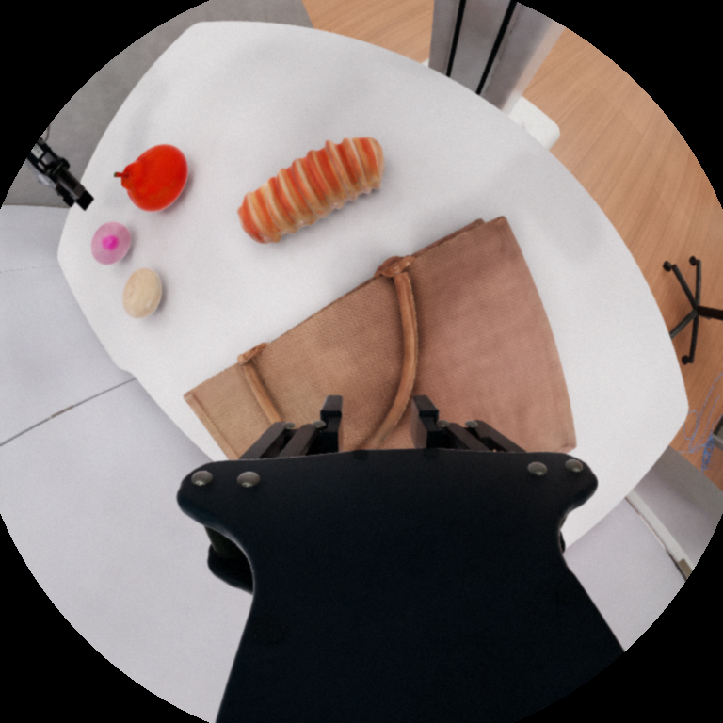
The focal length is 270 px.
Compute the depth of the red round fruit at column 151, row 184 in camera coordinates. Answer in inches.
7.3 in
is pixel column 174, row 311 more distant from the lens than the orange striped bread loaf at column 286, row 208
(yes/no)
yes
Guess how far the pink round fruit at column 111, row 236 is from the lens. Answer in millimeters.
218 mm
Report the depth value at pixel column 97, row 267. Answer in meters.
0.286 m
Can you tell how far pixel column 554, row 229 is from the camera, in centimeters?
20.3 cm
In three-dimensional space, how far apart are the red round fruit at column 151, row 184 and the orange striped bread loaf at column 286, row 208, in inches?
7.0 in
